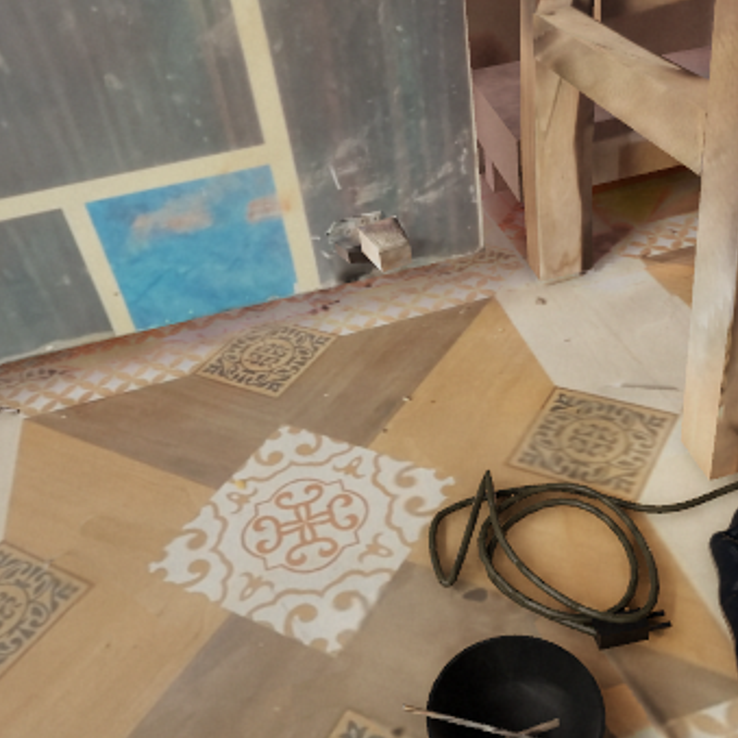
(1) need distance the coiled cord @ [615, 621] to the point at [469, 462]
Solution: The 3D distance between the coiled cord @ [615, 621] and the point at [469, 462] comes to 20 cm.
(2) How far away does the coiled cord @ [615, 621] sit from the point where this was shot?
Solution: The coiled cord @ [615, 621] has a depth from the camera of 51 cm.
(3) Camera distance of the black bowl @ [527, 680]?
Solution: The estimated depth of the black bowl @ [527, 680] from the camera is 49 cm.
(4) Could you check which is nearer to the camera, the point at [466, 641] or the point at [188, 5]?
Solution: Between the point at [466, 641] and the point at [188, 5], the one that comes first in depth is the point at [466, 641].
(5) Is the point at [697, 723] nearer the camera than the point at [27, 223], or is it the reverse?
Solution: Checking the point at [697, 723] against the point at [27, 223], the one with less depth is the point at [697, 723].
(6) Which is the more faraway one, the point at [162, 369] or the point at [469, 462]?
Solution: Checking the point at [162, 369] against the point at [469, 462], the farther from the camera turns out to be the point at [162, 369].
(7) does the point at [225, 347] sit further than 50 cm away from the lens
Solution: yes
